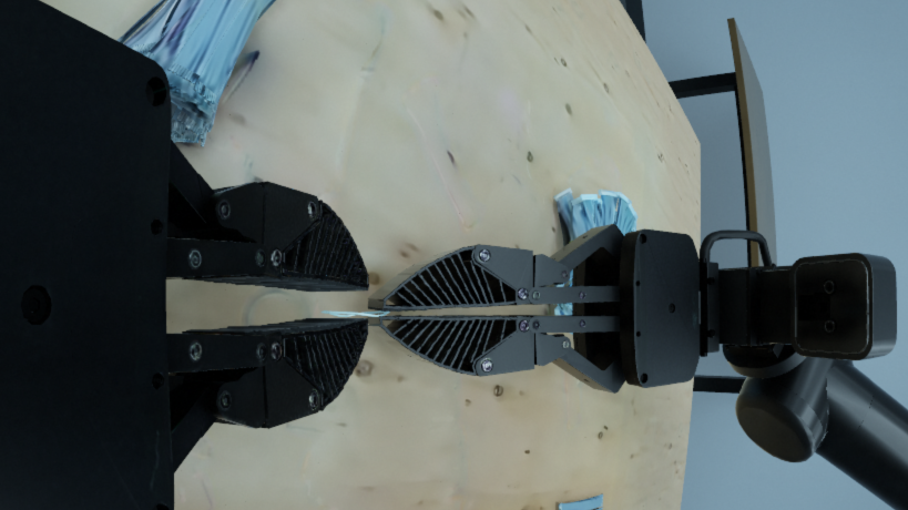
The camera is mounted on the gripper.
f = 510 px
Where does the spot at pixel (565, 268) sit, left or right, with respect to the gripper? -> right
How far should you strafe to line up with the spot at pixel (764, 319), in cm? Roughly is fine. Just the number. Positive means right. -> 19
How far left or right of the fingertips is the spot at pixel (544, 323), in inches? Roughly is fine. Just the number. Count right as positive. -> 3
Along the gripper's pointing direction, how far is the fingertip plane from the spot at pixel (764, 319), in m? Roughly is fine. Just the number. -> 0.08
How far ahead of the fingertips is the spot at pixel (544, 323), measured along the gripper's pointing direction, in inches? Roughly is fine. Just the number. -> 2
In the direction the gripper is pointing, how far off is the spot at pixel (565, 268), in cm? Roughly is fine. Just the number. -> 6
